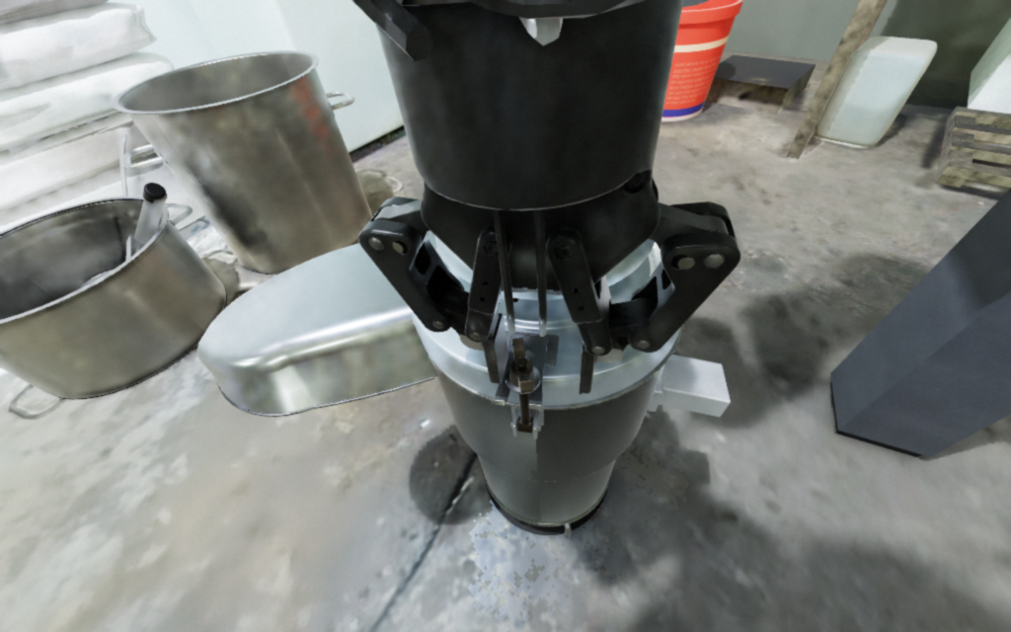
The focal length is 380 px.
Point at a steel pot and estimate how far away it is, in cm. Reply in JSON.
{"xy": [204, 125], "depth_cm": 72.3}
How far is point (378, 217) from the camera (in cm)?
15.2
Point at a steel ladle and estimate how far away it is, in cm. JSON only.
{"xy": [147, 231], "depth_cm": 75.8}
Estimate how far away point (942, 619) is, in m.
0.453
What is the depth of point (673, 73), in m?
1.322
